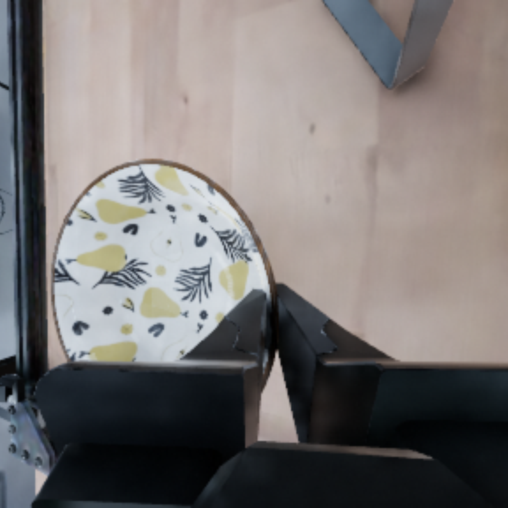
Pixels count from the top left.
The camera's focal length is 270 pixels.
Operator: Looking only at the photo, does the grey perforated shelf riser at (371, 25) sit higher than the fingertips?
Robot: Yes.
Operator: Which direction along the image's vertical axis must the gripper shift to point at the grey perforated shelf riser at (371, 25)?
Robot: Up.
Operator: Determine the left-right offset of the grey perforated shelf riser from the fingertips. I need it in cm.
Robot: 6.2 cm right.
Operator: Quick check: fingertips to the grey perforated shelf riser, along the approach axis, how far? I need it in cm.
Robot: 10.3 cm.
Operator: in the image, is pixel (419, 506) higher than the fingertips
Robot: No.
